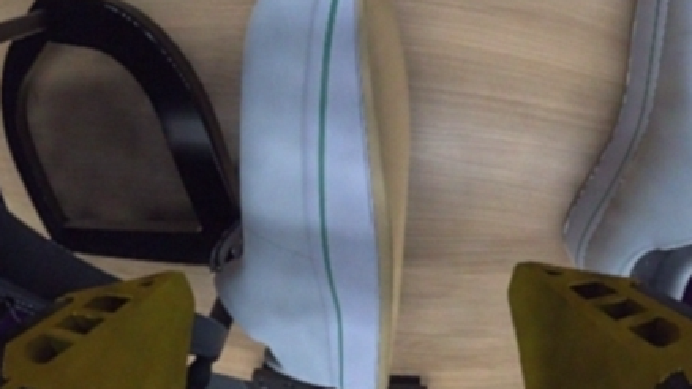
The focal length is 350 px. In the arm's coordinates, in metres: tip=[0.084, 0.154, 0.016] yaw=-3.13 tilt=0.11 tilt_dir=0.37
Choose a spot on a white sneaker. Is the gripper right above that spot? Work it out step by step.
White sneaker: at (308, 192)
Spot straight below the gripper: (357, 225)
Error right in the picture ≈ -0.016 m
Error up in the picture ≈ 0.011 m
Picture right, in the arm's axes = (cos(yaw), sin(yaw)) = (cos(-3.13), sin(-3.13)) = (-1.000, -0.012)
Picture up, in the arm's axes = (-sin(yaw), cos(yaw)) = (0.012, -1.000)
Move = error right · picture right + error up · picture up = -0.016 · (-1.000, -0.012) + 0.011 · (0.012, -1.000) = (0.016, -0.011) m
New position = tip + move = (0.084, 0.154) + (0.016, -0.011) = (0.100, 0.143) m
Length of the move = √(0.016² + (-0.011)²) = 0.019 m
Lined up (within 0.02 m)? 0.019 < 0.02, so yes
